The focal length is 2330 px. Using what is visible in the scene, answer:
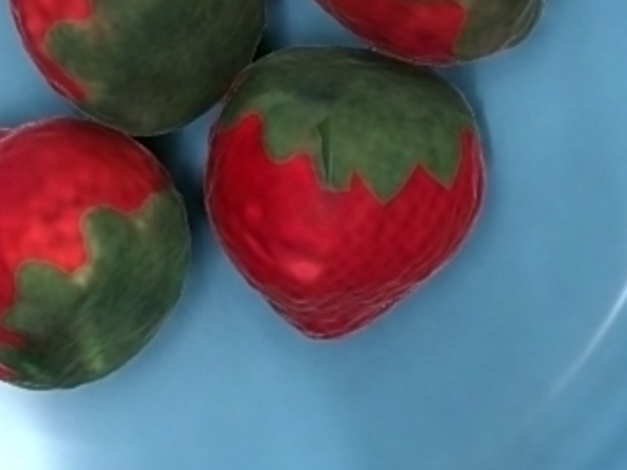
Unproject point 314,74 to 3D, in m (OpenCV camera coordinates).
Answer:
(0.000, -0.019, 0.279)

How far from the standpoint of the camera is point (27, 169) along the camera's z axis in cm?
27.2

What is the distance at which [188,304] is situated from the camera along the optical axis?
30.2 cm

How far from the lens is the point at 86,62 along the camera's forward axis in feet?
0.879

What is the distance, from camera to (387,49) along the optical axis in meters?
0.281

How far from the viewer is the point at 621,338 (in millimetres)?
306

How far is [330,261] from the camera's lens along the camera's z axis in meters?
0.274

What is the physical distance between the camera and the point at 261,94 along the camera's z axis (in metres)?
0.276

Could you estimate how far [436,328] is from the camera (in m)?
0.305

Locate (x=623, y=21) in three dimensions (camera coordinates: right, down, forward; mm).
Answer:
(41, -28, 305)

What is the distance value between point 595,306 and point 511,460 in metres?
0.023

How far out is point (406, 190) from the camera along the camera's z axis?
0.272m

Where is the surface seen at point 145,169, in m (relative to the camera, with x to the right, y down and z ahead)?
(-0.020, -0.008, 0.277)
